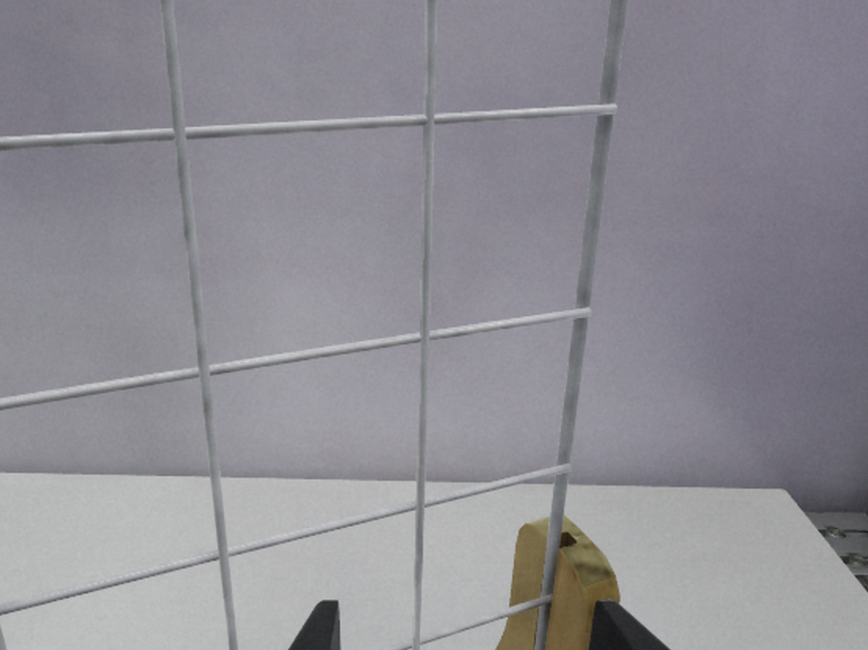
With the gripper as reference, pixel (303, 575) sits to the left.
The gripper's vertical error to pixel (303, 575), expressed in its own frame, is 25 centimetres down.
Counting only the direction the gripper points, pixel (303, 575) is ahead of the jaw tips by 28 centimetres.
